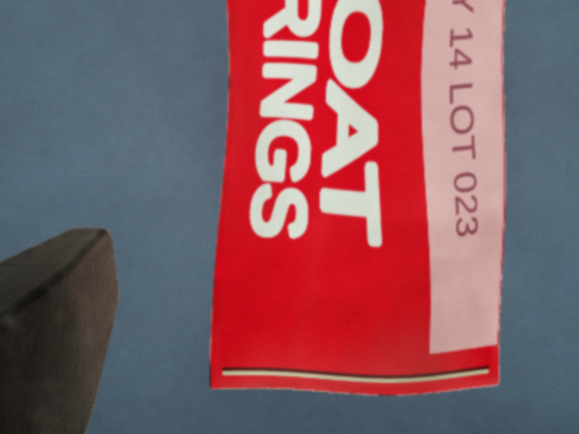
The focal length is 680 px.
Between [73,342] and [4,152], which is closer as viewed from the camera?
[73,342]

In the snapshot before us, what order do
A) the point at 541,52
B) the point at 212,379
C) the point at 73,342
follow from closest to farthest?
the point at 73,342
the point at 212,379
the point at 541,52

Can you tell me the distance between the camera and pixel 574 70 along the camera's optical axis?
0.677 ft

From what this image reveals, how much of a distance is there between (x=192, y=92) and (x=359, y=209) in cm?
13.3

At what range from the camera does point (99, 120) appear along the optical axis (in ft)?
0.686

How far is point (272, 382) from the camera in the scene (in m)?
0.090

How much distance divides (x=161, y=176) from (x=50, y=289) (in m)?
0.153

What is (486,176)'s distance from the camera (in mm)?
86

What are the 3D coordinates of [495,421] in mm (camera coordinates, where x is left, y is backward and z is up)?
(-68, -222, -68)

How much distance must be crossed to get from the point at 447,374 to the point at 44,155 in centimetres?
16.0

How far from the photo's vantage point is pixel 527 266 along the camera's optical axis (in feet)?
0.705

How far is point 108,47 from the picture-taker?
20.6 centimetres

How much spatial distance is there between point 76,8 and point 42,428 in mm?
170

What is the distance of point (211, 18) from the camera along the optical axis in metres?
0.205

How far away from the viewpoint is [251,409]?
8.72 inches

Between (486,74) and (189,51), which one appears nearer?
(486,74)

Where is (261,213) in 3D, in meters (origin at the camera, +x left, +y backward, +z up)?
(0.004, -0.087, 0.000)
